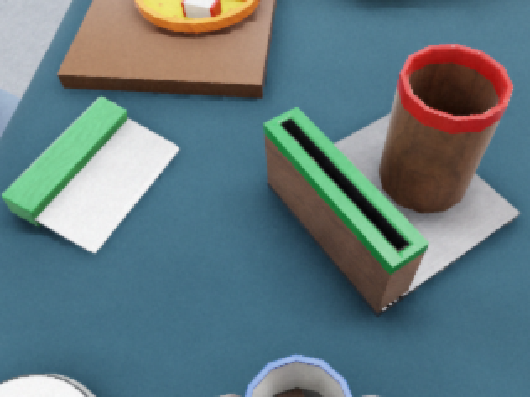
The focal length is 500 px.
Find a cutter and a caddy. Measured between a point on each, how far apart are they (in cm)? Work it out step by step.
Cutter: at (61, 201), depth ≈ 32.3 cm
Caddy: at (378, 208), depth ≈ 26.0 cm
Gap in the image plane ≈ 19.3 cm
Depth gap = 32.3 - 26.0 = 6.3 cm
Straight-line distance = √(gap in the image plane² + depth gap²) = √(19.3² + 6.3²) = 20.3 cm
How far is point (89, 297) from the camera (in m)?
0.30
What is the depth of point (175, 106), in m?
0.39
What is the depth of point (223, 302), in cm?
29.7
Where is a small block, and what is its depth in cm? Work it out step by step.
Pixel: (212, 5)
Edge pixels: (181, 5), (220, 5)
Span in pixels = 220 - 181 = 39 px
Physical span ≈ 3.2 cm
Distance = focal length × physical span / span in pixels = 500 × 3.2 / 39 = 41.0 cm
